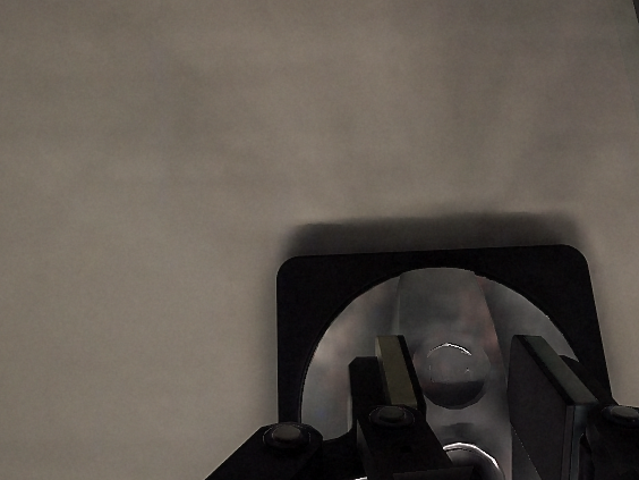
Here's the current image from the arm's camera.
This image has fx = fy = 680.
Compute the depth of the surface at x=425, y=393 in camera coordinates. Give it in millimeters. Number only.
167
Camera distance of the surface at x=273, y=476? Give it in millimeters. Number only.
103
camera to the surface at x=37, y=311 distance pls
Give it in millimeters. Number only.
190
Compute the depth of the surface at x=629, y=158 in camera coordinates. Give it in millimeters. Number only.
202
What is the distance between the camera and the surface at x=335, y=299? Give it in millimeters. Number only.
185
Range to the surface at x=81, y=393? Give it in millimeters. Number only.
183
